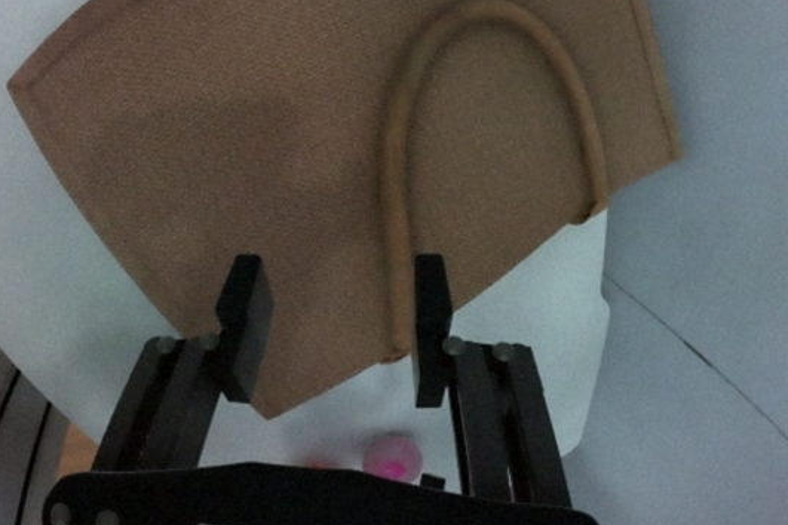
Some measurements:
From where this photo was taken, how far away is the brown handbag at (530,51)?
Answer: 21.4 centimeters
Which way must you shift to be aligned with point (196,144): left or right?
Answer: left
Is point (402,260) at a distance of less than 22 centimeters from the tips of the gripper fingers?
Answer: yes
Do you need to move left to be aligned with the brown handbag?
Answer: no
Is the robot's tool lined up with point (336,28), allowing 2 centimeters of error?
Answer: no
